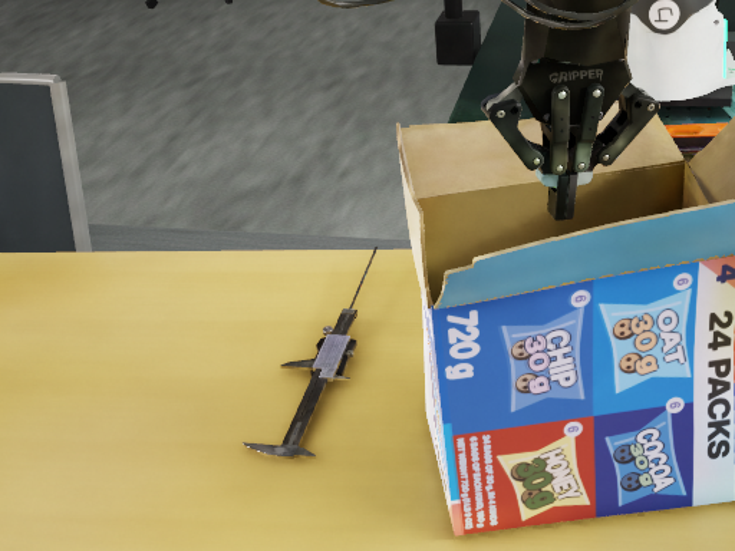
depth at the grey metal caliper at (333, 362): 1230 millimeters.
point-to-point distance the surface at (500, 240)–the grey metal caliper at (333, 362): 248 millimeters.
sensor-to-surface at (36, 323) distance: 1374 millimeters.
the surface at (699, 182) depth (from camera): 1016 millimeters.
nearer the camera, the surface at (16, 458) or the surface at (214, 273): The surface at (16, 458).
